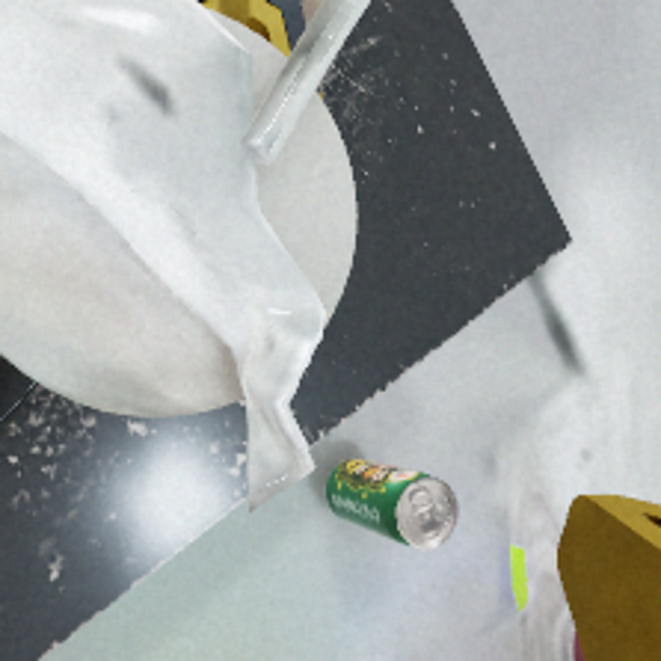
Let me know the depth of the spot at (561,552). Tell me briefly.
It's roughly 0.102 meters from the lens.
Let me know the depth of the spot at (211,34). Tell me briefly.
It's roughly 0.130 meters from the lens.
Let me know the depth of the spot at (155,256). Tell me briefly.
It's roughly 0.124 meters from the lens.
Let me know the depth of the spot at (90,345). Tell me briefly.
It's roughly 0.123 meters from the lens.
Let me know the depth of the spot at (60,289). Tell me briefly.
It's roughly 0.121 meters from the lens.
Let me know the depth of the spot at (336,502). Tell me briefly.
It's roughly 0.587 meters from the lens.
Find the distance between the spot at (632,535) and the camera. Tell me briefly.
Roughly 0.084 meters from the viewpoint.
